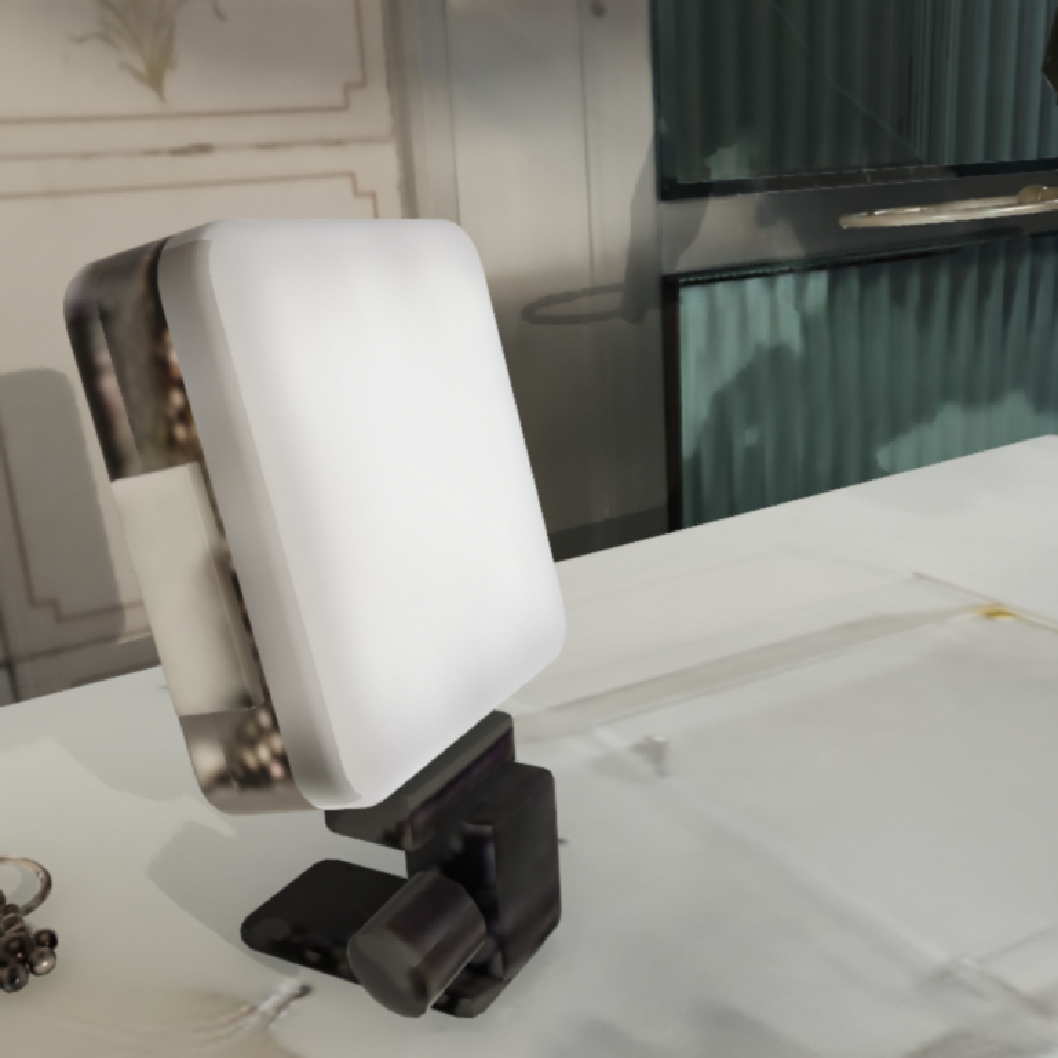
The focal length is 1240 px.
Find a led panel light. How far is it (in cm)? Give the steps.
Location: (365, 491)
Opposite edges: (252, 219), (473, 1017)
Span in pixels = √((473 − 252)² + (1017 − 219)²) = 828 px
Physical span ≈ 11.0 cm
Depth = focal length × physical span ÷ span in pixels = 1240 × 11.0 ÷ 828 = 16.5 cm
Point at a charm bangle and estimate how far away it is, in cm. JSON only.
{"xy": [953, 211], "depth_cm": 29.6}
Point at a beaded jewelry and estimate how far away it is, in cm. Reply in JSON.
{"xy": [36, 952], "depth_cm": 18.7}
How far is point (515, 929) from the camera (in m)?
0.175
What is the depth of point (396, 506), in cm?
16.0
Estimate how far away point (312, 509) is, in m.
0.144
